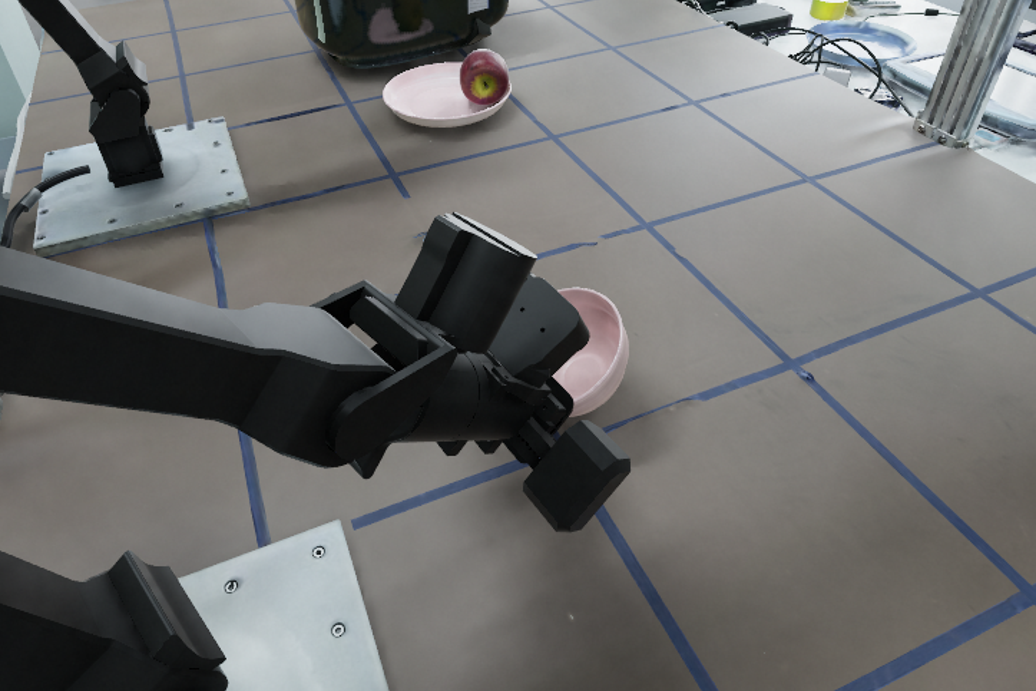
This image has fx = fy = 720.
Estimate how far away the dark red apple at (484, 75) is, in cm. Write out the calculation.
Physical size ≈ 8.1 cm
Edges: (484, 48), (484, 104)
Apparent size = 104 - 48 = 56 px
Distance from the camera = focal length * physical size / apparent size = 720 * 8.1 / 56 = 104.1 cm
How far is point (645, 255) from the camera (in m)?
0.814
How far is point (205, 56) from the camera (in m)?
1.327
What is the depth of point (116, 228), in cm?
87.1
